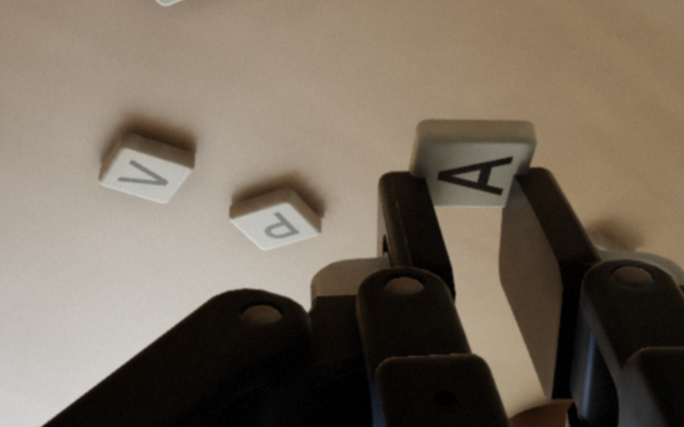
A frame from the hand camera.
The camera sees pixel (271, 131) at a depth of 240 millimeters.
From where the picture was taken, the letter tile at (453, 154) is about 161 millimeters away.
Along the camera's viewing axis, pixel (114, 345) is 333 millimeters out.
Along the camera's viewing axis, pixel (276, 206) is 258 millimeters out.
Of the pair pixel (501, 166) and pixel (104, 139), the one farther out is pixel (104, 139).
The distance from the camera to pixel (482, 38) is 215 millimeters.
